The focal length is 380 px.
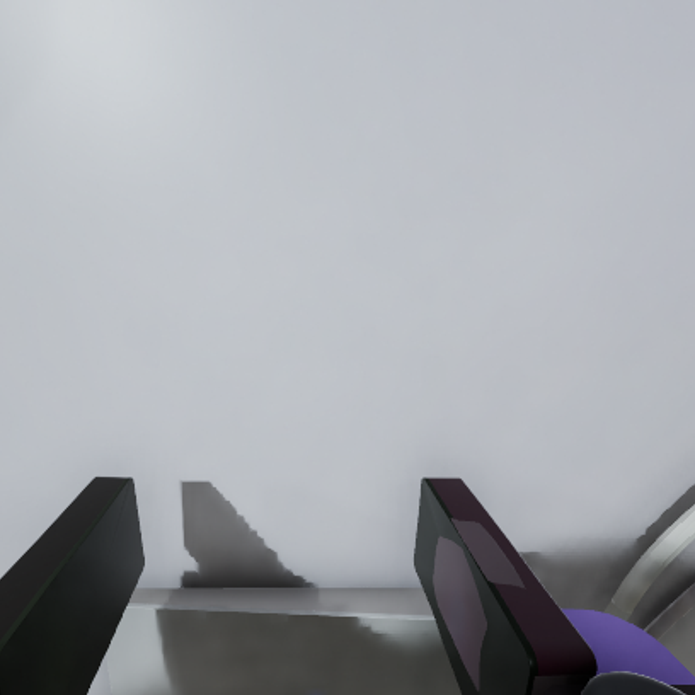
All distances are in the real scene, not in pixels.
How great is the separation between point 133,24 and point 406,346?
0.087 metres

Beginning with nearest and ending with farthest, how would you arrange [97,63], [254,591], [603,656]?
[603,656] < [97,63] < [254,591]

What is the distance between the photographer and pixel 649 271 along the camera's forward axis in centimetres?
9.8

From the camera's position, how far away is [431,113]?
8.5 cm

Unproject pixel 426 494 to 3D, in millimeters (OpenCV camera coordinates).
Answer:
(14, 29, 75)

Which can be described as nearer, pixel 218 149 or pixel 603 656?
pixel 603 656

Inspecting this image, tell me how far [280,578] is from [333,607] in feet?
0.052

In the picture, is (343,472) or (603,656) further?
(343,472)

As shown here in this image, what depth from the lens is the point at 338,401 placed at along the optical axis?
0.307 feet

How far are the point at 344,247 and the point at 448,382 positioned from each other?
40 millimetres

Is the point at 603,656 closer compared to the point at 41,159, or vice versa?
the point at 603,656

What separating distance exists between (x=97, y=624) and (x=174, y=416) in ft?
0.145

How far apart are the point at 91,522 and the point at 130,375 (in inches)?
1.53

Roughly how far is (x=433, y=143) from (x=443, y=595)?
8.7cm

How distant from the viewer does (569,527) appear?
0.108 meters

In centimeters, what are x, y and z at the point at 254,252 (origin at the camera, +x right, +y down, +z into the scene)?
(-2.2, -2.1, 8.5)

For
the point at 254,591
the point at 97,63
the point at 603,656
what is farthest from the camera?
the point at 254,591

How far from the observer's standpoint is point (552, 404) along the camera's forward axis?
0.101m

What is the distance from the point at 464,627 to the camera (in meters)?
0.058

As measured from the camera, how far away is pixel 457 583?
61 millimetres

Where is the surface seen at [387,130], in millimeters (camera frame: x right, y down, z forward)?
(7, -45, 85)

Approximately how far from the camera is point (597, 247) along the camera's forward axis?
0.314ft

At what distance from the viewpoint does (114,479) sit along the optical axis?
0.220ft
